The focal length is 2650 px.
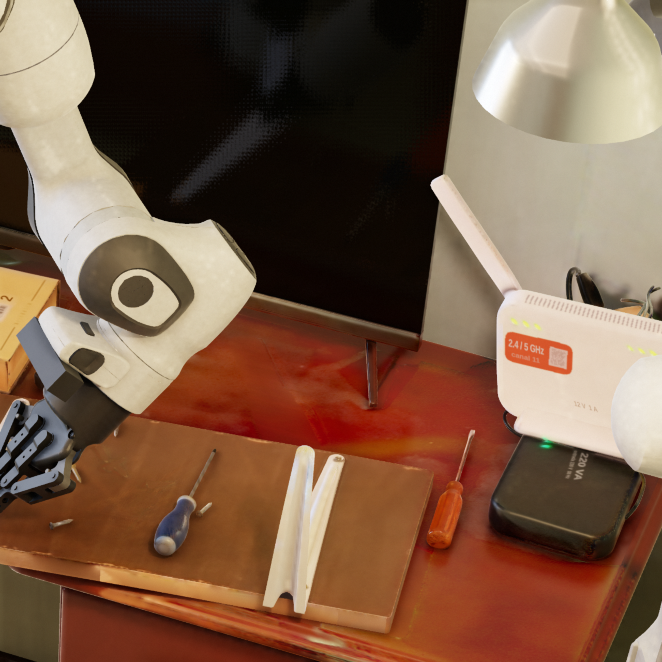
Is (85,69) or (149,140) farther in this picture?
(149,140)

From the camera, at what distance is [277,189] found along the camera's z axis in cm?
269.5

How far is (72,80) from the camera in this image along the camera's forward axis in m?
2.196

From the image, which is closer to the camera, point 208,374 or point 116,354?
point 116,354

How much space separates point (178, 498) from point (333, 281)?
31.8 centimetres

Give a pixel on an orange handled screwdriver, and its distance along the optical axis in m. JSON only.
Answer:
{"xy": [442, 525], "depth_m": 2.542}

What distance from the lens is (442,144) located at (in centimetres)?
260.8

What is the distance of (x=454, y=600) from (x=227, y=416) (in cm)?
34.7

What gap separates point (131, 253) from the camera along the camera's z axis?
2.324 m

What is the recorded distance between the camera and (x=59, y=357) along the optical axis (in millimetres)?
2373

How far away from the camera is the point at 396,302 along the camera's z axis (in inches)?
107.10

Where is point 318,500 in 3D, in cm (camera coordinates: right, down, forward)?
(-1.2, 16.3, 255.1)

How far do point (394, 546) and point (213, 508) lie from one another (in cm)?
17.7

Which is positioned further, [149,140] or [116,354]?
[149,140]

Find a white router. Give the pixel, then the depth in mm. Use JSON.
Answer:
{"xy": [552, 361], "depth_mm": 2612}

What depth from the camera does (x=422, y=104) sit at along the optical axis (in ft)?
8.505

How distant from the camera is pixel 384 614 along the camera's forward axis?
2.430m

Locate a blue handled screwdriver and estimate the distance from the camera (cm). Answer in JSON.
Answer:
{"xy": [163, 543], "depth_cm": 245.4}

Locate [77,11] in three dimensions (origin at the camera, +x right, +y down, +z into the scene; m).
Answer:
(-0.211, -0.265, 2.201)

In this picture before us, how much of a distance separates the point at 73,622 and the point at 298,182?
0.501m
